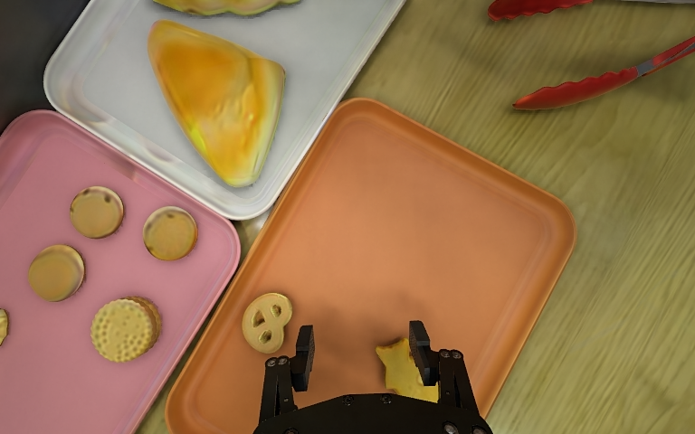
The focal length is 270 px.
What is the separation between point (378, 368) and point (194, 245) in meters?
0.18

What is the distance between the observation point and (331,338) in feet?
0.70

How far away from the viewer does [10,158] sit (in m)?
0.22

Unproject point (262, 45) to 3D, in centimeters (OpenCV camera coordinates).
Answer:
(-7.2, -14.6, 22.7)

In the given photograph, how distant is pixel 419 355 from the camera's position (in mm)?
145

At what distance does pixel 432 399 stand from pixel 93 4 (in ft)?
1.35

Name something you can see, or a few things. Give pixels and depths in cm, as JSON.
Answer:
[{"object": "brown round cookie", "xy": [60, 281], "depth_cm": 21.0}, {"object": "yellow textured round cookie", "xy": [112, 333], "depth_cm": 20.3}, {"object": "pretzel-shaped cookie", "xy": [269, 328], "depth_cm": 20.7}, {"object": "golden triangular pastry", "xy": [224, 80], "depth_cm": 18.5}]

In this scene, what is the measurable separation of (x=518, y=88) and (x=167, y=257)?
0.32 meters

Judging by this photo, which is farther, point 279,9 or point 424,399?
point 279,9

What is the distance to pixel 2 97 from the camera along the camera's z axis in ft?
0.66

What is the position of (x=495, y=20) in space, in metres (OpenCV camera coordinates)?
(0.123, -0.164, 0.222)

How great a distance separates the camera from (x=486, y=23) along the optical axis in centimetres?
22.9

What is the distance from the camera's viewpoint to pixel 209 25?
228 mm

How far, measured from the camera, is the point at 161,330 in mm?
216

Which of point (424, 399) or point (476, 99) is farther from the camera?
point (476, 99)

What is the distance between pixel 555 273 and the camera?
203mm

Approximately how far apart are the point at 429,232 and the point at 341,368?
0.13 m
